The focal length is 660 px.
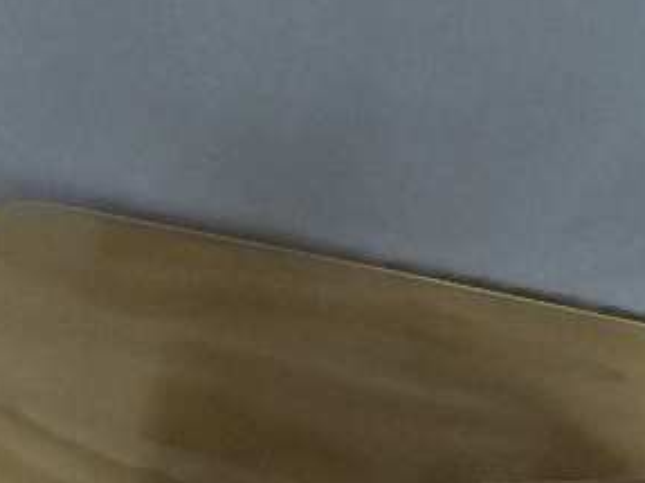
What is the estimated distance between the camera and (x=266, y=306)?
0.481 meters

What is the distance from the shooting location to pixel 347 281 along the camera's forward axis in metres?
0.494

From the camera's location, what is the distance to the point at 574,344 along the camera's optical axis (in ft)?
1.609

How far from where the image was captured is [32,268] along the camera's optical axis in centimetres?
47.7

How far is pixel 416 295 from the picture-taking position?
0.494 m

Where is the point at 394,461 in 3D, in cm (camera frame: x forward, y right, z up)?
(45.0, 4.5, -14.6)

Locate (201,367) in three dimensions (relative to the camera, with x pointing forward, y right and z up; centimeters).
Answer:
(46.1, -8.7, -8.8)

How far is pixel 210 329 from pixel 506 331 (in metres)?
0.212

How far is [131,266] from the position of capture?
0.484 metres

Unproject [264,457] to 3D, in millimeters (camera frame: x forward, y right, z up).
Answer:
(444, -41, -143)

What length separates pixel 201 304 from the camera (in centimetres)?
47.8

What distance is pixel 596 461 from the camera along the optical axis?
0.462 m

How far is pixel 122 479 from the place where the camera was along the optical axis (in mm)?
430
